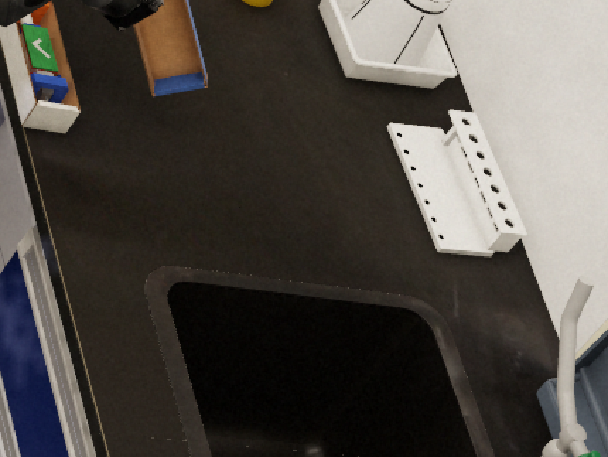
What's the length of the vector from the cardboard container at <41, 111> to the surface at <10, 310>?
0.28 m

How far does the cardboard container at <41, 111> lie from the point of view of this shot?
4.03 m

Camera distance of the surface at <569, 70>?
4.38 m

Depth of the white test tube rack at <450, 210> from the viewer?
4.38 m

